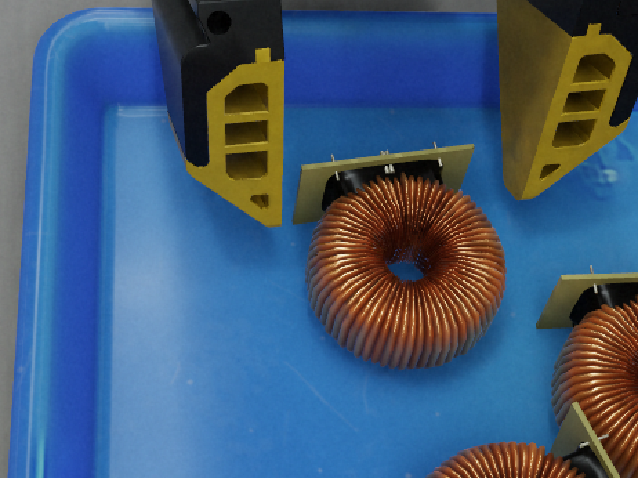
**In three-dimensional space, how far apart are the finished coil at pixel <354, 311> and the spot at <633, 131>? Round it.**
0.13 meters

**please estimate depth for the finished coil at pixel <354, 311>
Round it.**
Somewhere near 0.37 meters.

**For the spot at <160, 221> and the spot at <39, 384>, whose distance to the camera is larger?**
The more distant is the spot at <160, 221>.

**Of the spot at <356, 434> and the spot at <633, 131>, which lies nearer to the camera?**
The spot at <356, 434> is closer to the camera.

